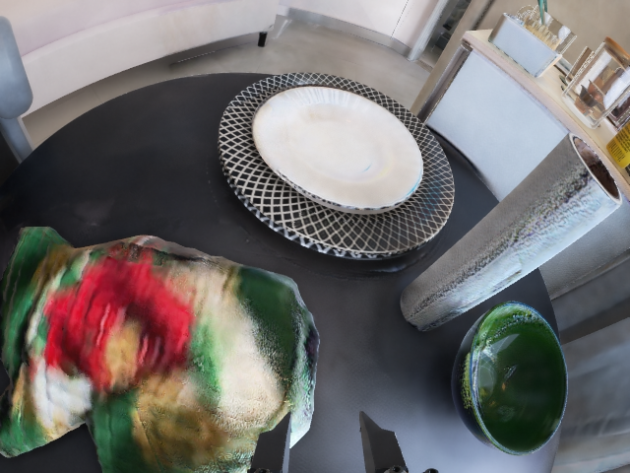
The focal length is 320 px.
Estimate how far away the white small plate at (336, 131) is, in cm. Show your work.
True size ≈ 18.9 cm
Opposite edges: (257, 106), (418, 186)
Size in pixels = sqrt((418 - 257)^2 + (186 - 106)^2) = 180 px
Distance from the camera = focal length * true size / size in pixels = 320 * 18.9 / 180 = 33.6 cm
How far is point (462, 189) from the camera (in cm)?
39.4
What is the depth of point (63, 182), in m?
0.25
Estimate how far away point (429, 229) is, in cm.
29.8
